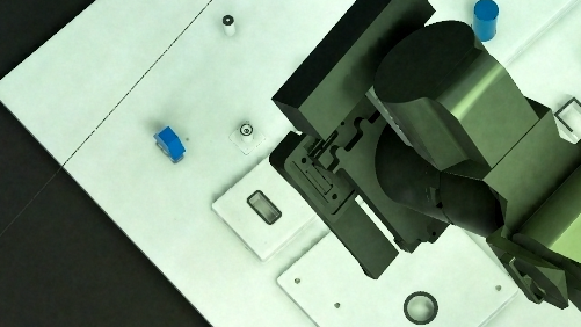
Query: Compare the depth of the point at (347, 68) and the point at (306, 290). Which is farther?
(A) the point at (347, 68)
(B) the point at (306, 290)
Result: (B) the point at (306, 290)
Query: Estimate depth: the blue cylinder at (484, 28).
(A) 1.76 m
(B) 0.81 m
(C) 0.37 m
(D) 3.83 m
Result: (A) 1.76 m
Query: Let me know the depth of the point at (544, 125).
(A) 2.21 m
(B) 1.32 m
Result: (B) 1.32 m
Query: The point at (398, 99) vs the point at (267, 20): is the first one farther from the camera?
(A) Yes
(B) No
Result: (B) No
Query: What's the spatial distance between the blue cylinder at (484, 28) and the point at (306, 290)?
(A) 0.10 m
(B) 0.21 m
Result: (B) 0.21 m
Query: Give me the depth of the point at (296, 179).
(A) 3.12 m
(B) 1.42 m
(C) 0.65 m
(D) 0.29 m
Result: (B) 1.42 m
